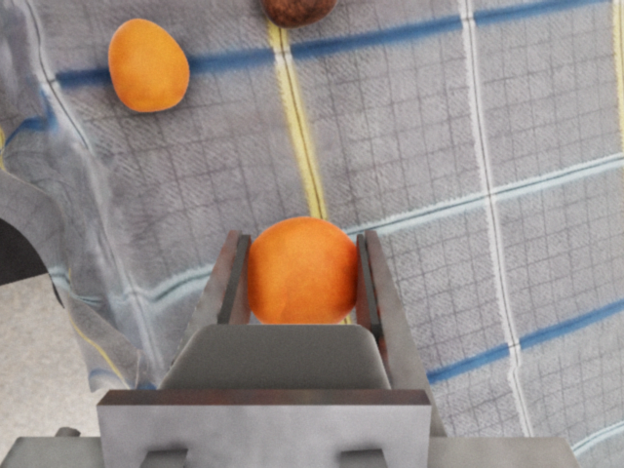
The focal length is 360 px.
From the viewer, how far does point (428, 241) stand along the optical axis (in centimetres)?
22.7

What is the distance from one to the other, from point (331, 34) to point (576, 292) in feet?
0.80

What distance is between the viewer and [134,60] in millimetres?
148

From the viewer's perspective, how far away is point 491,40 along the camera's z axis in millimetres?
215

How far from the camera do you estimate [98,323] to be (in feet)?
0.77

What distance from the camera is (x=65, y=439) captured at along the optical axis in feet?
0.20

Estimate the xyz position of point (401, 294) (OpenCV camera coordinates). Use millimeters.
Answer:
(57, 39, 229)

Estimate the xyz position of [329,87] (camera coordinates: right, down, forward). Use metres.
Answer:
(0.010, -0.082, 0.200)

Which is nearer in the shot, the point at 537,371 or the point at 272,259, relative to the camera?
the point at 272,259

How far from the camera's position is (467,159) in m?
0.22

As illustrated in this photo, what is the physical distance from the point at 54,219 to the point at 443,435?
0.31 metres

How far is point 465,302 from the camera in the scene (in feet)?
0.78

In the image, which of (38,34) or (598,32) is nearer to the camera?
(38,34)

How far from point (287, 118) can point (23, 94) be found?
5.27 inches

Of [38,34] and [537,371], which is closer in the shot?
[38,34]

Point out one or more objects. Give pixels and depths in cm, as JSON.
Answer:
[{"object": "orange egg-shaped fruit", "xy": [150, 64], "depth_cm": 15.1}, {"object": "orange mandarin", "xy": [308, 275], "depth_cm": 11.0}]

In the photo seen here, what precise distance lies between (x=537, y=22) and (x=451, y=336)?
0.20 m

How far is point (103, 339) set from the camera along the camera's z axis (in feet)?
0.81
